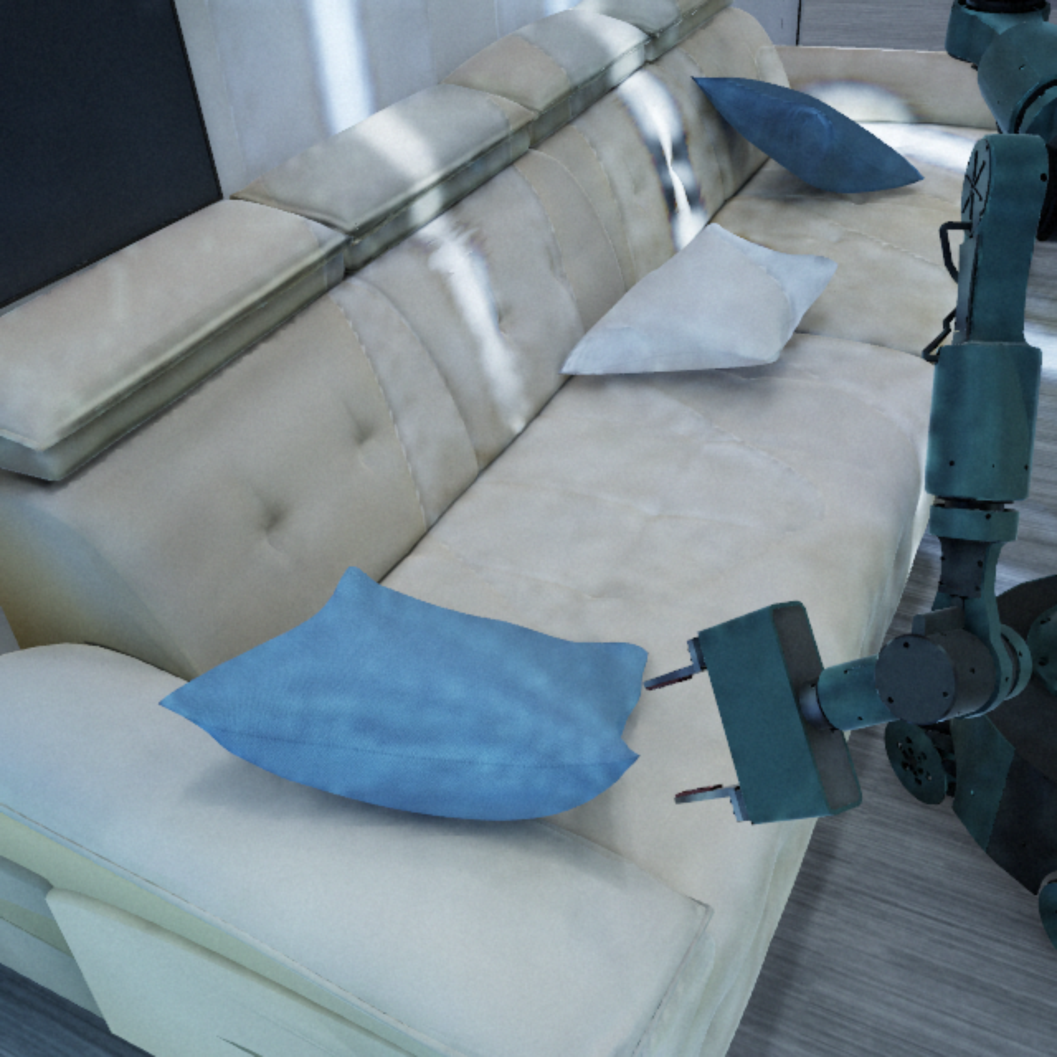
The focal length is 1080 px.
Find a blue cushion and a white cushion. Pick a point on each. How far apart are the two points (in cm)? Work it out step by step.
Blue cushion: pixel (464, 682), depth ≈ 98.0 cm
White cushion: pixel (717, 311), depth ≈ 177.6 cm
Offset across the image ≈ 62.1 cm
Depth offset = 177.6 - 98.0 = 79.6 cm
Straight-line distance = √(offset across the image² + depth offset²) = √(62.1² + 79.6²) = 101.0 cm
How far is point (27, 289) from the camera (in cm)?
135.5
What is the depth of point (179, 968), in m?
1.115
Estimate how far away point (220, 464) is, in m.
1.337
